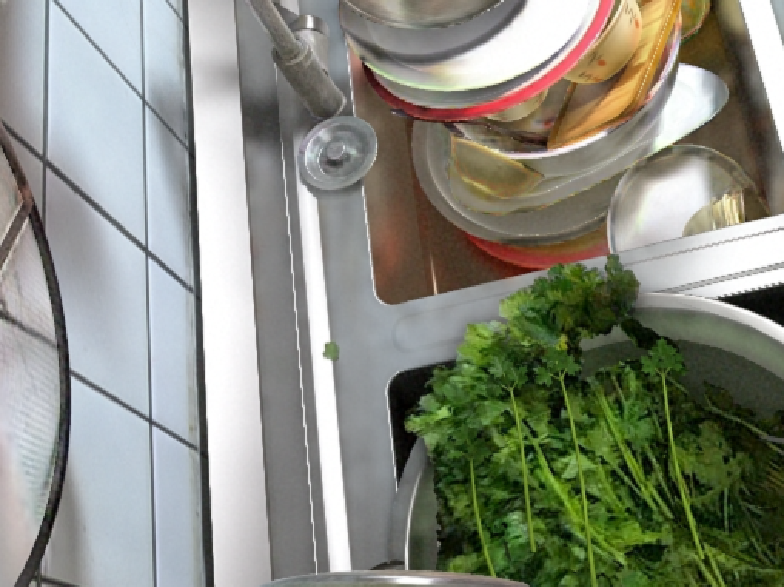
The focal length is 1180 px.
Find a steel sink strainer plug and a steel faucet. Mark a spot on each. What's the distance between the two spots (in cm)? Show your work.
Steel sink strainer plug: pixel (330, 161), depth ≈ 121.1 cm
Steel faucet: pixel (318, 87), depth ≈ 118.5 cm
Gap across the image ≈ 7.1 cm
Depth gap = 121.1 − 118.5 = 2.6 cm
Distance = √(gap across the image² + depth gap²) = √(7.1² + 2.6²) = 7.6 cm
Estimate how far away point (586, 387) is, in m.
1.04
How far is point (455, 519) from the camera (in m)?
1.04
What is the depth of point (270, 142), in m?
1.19
